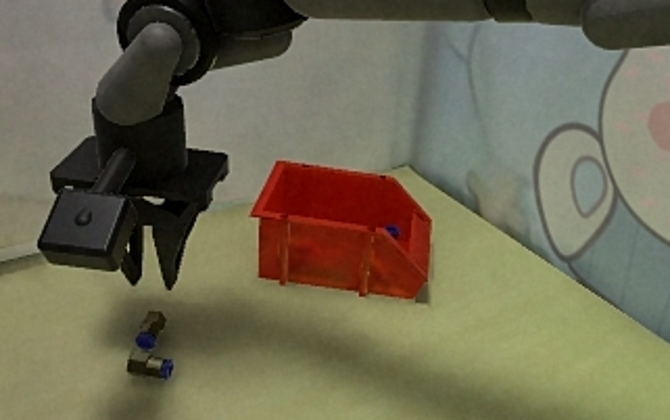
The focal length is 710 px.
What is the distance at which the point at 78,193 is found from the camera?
1.426 ft

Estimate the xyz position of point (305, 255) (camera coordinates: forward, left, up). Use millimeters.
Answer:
(633, 23, -41)

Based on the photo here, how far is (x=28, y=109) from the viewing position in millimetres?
582

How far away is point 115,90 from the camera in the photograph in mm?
447

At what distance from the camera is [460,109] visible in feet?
2.613

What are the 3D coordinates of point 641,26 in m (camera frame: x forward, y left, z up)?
(0.292, -0.131, 0.077)

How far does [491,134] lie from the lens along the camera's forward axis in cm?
76.5

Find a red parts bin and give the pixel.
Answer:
(322, 216)

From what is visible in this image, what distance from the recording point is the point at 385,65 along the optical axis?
0.801 meters

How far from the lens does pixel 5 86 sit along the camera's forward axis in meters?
0.563

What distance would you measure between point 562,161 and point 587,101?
70 mm

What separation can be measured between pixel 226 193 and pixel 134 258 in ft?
0.682

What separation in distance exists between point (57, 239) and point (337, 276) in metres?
0.274

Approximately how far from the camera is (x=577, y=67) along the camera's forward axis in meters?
0.667
